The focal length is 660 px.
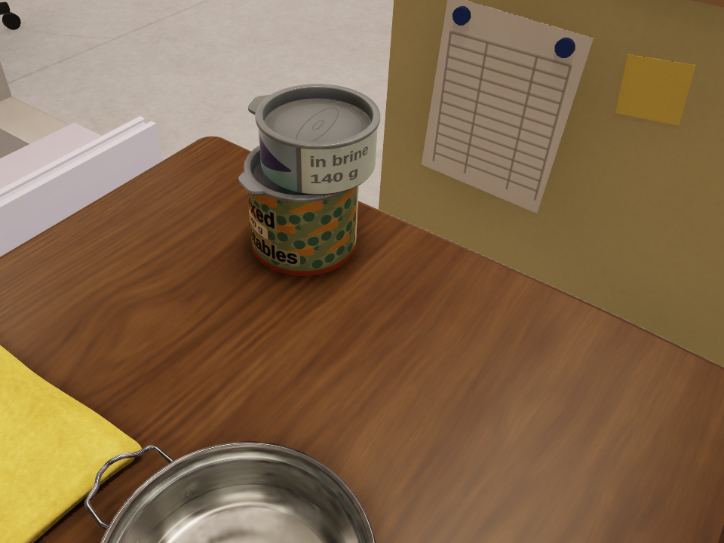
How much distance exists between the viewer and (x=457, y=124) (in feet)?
3.255

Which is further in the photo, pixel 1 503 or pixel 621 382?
pixel 621 382

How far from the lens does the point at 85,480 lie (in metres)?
0.271

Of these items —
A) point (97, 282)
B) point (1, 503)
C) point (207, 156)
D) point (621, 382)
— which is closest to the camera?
point (1, 503)

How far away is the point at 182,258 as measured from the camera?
387mm

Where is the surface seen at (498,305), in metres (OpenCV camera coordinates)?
(0.075, 0.019, 0.369)

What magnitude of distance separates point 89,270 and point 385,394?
18.7 cm

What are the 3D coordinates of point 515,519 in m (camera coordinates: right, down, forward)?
(0.063, 0.103, 0.276)

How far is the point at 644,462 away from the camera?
0.300 meters

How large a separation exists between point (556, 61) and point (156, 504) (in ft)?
2.537

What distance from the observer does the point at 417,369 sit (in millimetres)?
333

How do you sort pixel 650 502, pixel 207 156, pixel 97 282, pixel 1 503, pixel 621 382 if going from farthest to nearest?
pixel 207 156, pixel 97 282, pixel 621 382, pixel 650 502, pixel 1 503

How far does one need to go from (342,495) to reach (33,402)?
0.153 meters

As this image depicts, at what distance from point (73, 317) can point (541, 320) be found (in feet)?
0.824

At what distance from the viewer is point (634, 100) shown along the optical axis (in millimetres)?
827

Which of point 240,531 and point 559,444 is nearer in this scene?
point 240,531

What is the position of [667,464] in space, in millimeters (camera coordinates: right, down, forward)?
(135, 86, 299)

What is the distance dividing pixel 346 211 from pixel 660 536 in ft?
0.689

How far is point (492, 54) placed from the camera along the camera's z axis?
0.899m

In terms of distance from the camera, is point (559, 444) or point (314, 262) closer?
point (559, 444)

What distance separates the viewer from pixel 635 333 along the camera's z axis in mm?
358

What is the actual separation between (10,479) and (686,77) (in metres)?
0.791

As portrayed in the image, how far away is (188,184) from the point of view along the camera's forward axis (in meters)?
0.442
